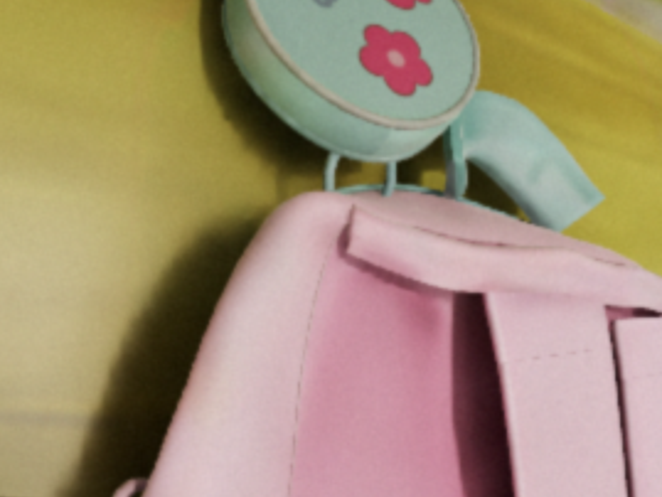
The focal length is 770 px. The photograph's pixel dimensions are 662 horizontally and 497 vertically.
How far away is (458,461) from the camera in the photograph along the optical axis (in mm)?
217

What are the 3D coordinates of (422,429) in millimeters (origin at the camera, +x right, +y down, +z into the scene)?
(25, 51, 211)

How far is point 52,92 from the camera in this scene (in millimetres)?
206

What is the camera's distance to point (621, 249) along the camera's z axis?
1.163ft

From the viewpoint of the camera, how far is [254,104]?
245 millimetres

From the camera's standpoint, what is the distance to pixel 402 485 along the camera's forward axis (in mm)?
203

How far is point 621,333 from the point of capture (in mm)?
253

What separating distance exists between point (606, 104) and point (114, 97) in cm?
25.8

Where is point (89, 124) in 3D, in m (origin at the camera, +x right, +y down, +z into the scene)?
(-0.070, -0.035, 0.211)

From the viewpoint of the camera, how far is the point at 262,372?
0.176 metres

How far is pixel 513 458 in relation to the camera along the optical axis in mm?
202

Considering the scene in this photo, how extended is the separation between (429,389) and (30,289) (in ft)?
0.373

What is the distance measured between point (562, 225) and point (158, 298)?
153mm

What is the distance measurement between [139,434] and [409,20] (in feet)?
0.506

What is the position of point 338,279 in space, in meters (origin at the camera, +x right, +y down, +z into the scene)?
(0.002, 0.008, 0.197)

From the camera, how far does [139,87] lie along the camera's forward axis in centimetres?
22.2
